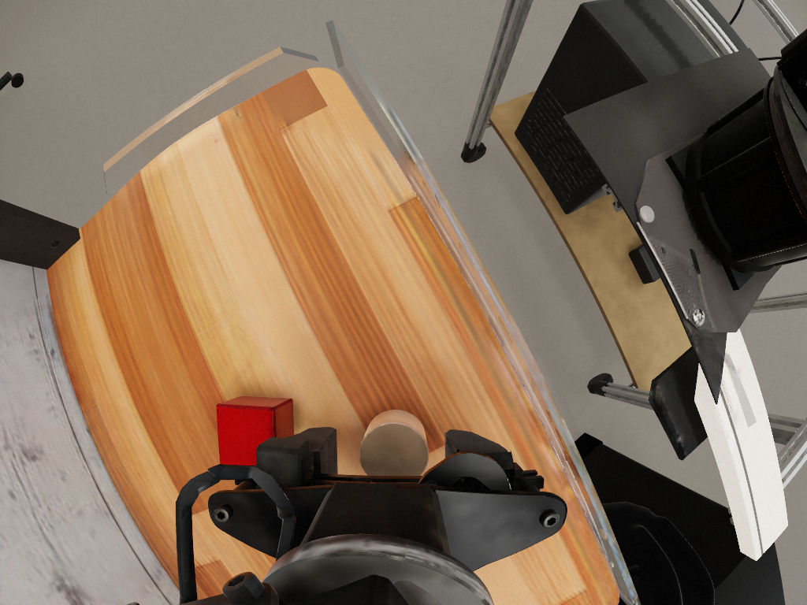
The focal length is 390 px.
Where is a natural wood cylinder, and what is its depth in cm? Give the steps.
Position in the image: (399, 447)
Edge pixels: (360, 442), (426, 442)
Apparent size = 426 − 360 = 66 px
True size ≈ 2.7 cm
Distance = focal length × true size ÷ apparent size = 390 × 2.7 ÷ 66 = 16.0 cm
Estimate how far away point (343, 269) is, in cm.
19.1
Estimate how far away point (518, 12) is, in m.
0.331
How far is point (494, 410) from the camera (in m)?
0.184
